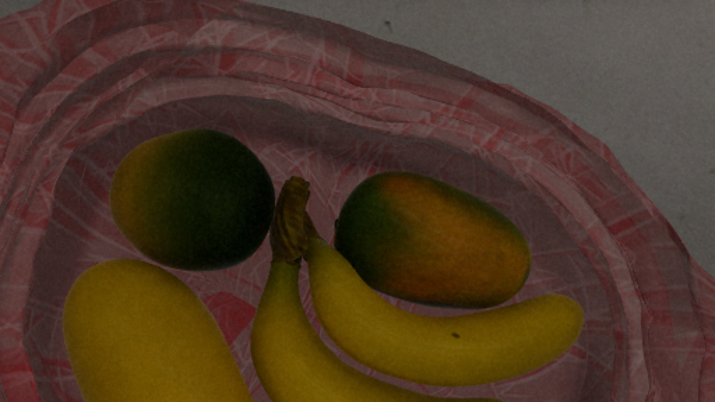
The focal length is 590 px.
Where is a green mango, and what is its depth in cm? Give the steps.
Position in the image: (219, 191)
Endpoints: (108, 200), (275, 200)
Size in the image = 275 − 108 = 167 px
True size ≈ 8.2 cm
Depth = focal length × true size ÷ size in the image = 590 × 8.2 ÷ 167 = 29.0 cm
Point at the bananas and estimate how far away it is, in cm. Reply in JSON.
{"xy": [535, 327], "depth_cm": 30.3}
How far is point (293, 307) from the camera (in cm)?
30.5
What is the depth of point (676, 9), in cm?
49.3
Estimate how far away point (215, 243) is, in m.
0.28
